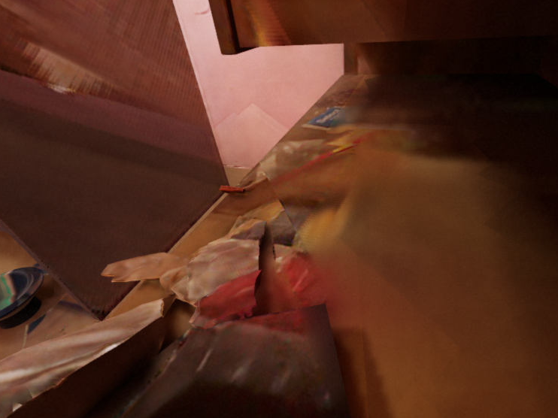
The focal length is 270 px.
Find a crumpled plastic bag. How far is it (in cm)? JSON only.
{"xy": [32, 380], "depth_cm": 10.5}
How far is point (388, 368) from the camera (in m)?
0.149
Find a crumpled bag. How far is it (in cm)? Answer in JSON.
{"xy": [207, 270], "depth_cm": 18.1}
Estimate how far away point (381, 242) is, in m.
0.226
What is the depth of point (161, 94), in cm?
77.0
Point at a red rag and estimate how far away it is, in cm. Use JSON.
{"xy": [234, 294], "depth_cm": 16.1}
